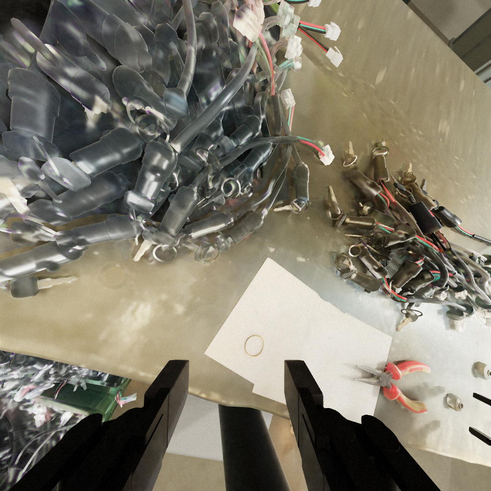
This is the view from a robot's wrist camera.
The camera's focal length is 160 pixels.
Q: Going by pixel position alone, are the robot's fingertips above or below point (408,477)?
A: above
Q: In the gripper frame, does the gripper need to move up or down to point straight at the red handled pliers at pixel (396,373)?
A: down
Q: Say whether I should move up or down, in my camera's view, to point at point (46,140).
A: up
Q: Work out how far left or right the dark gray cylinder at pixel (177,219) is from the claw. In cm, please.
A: left 7
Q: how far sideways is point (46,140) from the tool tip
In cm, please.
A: left 15
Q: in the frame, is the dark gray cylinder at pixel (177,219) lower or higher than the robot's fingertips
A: higher
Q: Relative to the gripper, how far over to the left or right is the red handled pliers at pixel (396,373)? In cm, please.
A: right 24
